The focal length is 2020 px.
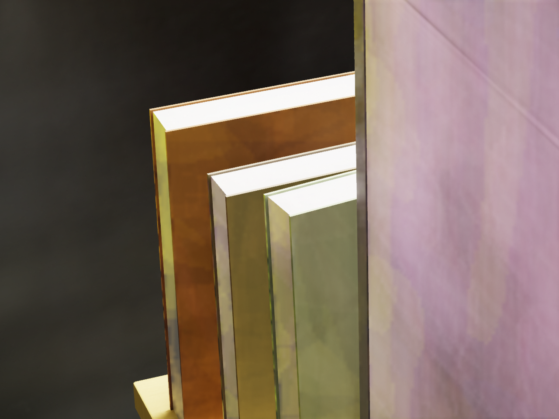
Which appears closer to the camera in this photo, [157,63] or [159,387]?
[159,387]

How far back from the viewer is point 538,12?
0.92 metres

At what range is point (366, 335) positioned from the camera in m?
1.24

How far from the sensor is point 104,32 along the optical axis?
6.420 ft

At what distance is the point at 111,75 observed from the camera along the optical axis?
78.38 inches

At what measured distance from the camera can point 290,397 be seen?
1.35m

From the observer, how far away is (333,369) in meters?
1.33

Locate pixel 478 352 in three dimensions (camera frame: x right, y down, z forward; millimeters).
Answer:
(106, 76, 1071)

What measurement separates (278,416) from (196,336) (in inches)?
7.52

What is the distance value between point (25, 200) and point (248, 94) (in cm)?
56.3

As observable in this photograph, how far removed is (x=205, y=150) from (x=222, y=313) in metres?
0.12

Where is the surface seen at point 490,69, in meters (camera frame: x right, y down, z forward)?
(0.103, -0.069, 0.984)

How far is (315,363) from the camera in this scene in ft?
4.34

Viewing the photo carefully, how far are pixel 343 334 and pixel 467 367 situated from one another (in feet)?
0.79

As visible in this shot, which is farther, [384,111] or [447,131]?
[384,111]

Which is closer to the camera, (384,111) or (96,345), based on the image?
(384,111)

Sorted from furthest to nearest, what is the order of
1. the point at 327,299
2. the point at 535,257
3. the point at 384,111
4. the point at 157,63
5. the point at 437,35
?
the point at 157,63 → the point at 327,299 → the point at 384,111 → the point at 437,35 → the point at 535,257

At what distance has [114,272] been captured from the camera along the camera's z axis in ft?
7.02

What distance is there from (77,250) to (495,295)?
43.60 inches

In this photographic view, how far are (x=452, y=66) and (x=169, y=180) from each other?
482 mm

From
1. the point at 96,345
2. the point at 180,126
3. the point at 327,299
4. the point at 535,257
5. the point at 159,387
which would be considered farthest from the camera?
the point at 96,345

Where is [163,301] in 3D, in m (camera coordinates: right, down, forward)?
(-0.090, 0.072, 1.571)

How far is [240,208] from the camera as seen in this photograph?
138.2cm
